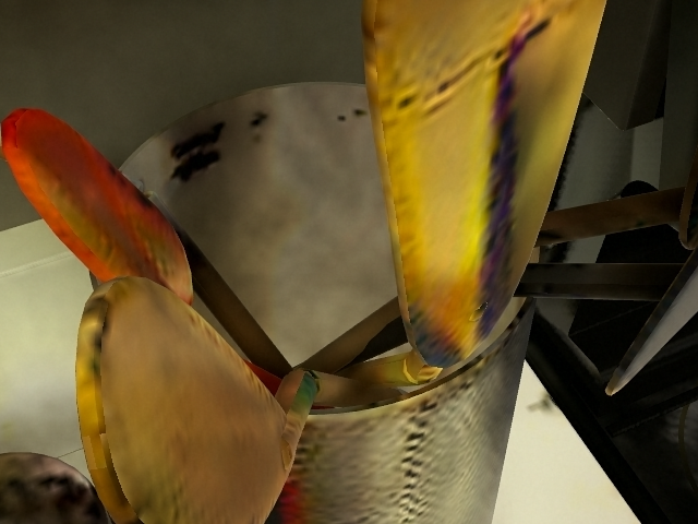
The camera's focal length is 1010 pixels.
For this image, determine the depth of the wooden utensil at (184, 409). About 15.3 cm.
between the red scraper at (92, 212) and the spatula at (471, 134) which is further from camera The red scraper.
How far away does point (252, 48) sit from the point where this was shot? About 35.4 cm.
